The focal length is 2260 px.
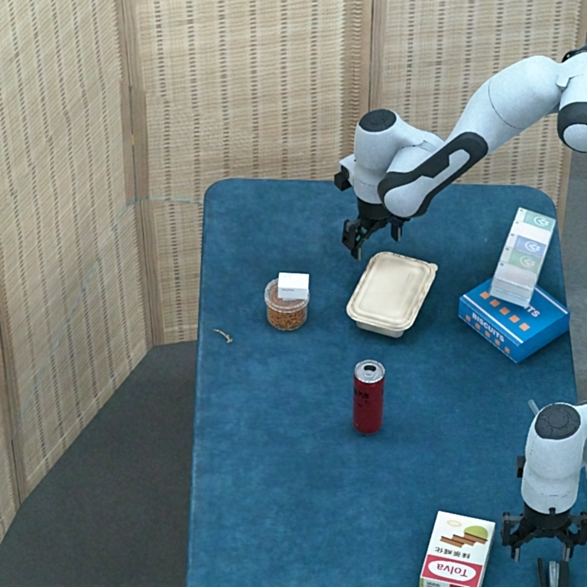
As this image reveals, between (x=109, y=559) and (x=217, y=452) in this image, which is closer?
(x=217, y=452)

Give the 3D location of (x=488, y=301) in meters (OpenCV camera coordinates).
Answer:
(0.372, 0.015, 4.326)

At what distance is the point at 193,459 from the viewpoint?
4120mm

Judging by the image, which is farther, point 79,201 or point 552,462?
point 79,201

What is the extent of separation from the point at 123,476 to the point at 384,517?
115.7 cm

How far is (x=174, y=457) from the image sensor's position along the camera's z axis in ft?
16.695

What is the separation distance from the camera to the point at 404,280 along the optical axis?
437.0cm

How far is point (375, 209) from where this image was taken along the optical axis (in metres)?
4.275

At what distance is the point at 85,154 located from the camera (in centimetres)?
466.0

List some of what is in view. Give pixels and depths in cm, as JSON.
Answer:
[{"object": "clear jar", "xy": [289, 319], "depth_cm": 431.9}, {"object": "red soda can", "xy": [374, 399], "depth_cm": 408.7}]

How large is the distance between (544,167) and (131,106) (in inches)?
38.78

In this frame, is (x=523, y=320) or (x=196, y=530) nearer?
(x=196, y=530)

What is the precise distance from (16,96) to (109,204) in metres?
0.588

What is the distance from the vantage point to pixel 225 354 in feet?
14.111

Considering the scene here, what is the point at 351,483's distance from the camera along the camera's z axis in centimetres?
408.1

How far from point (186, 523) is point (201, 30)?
42.84 inches

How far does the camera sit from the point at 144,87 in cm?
473.8

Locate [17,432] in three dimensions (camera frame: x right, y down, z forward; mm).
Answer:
(-590, 297, 4842)
